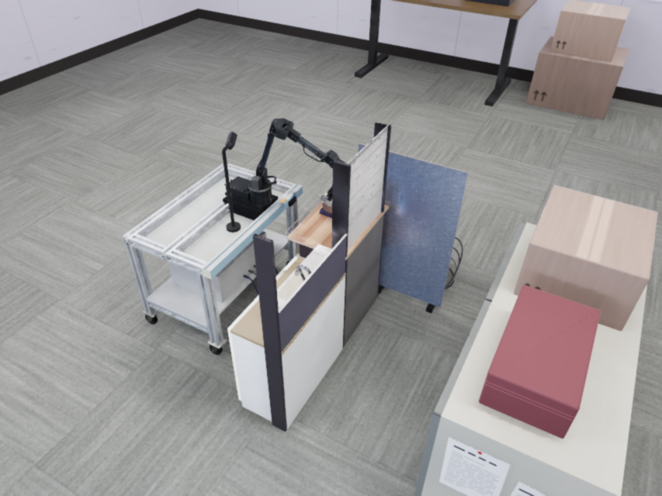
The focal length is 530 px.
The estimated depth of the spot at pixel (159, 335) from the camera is 7.7ft.
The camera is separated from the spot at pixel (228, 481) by 6.1ft.
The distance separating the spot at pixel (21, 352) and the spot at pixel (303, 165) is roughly 6.5ft.
